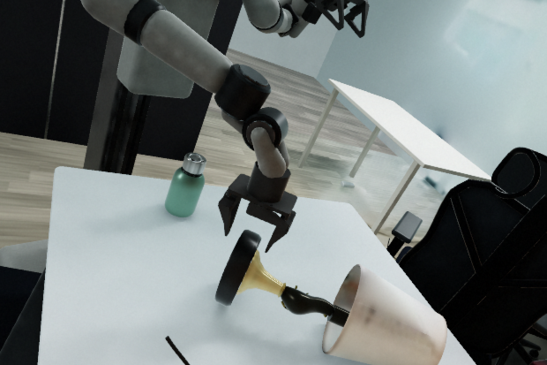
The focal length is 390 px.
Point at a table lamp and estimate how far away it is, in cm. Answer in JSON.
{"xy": [358, 314], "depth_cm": 62.3}
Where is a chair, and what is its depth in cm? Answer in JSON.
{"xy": [538, 236], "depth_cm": 111.5}
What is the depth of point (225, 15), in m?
2.139
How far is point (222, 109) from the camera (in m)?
0.543
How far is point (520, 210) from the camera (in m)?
1.127
